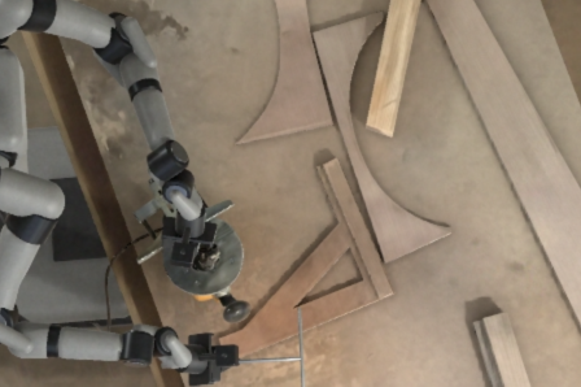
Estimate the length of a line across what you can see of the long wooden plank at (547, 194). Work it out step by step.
True size: about 12.8 cm
Edge pixels: (524, 208), (575, 179)
Size in the image = sqrt((575 - 524)^2 + (208 - 179)^2) = 59 px
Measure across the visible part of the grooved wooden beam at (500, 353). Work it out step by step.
True size: about 7.6 cm
Edge pixels: (484, 359), (518, 348)
Size in the image = sqrt((518 - 484)^2 + (359 - 348)^2) = 36 px
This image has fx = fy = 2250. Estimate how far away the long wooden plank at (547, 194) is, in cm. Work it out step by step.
Depth = focal length * true size / size in the image = 2250 * 12.8 / 59 = 488.1 cm
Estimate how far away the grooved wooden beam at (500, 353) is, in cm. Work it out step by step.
Depth = focal length * true size / size in the image = 2250 * 7.6 / 36 = 475.0 cm
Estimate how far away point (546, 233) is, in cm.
474.0
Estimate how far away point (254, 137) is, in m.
4.790
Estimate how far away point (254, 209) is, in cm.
475.9
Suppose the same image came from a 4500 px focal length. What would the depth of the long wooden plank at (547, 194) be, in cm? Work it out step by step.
Depth = focal length * true size / size in the image = 4500 * 12.8 / 59 = 976.3 cm
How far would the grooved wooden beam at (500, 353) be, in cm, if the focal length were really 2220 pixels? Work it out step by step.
Depth = focal length * true size / size in the image = 2220 * 7.6 / 36 = 468.7 cm
